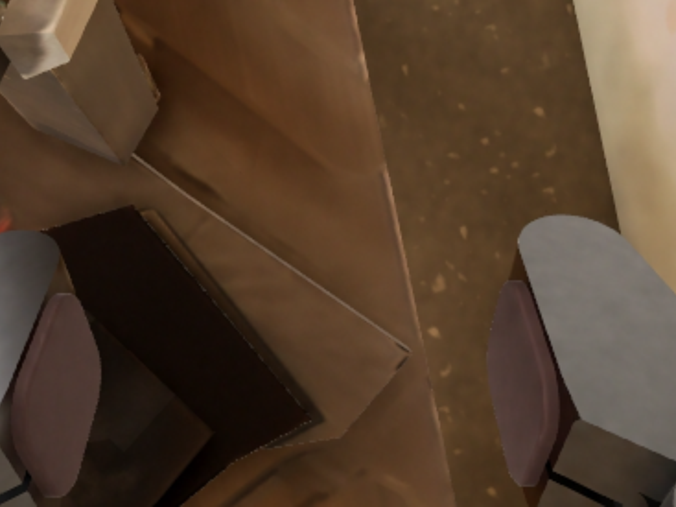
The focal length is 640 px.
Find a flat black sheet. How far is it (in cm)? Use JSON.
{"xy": [118, 268], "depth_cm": 29.9}
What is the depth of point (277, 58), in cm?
32.1
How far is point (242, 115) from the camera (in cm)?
32.3
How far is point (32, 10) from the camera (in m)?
0.160
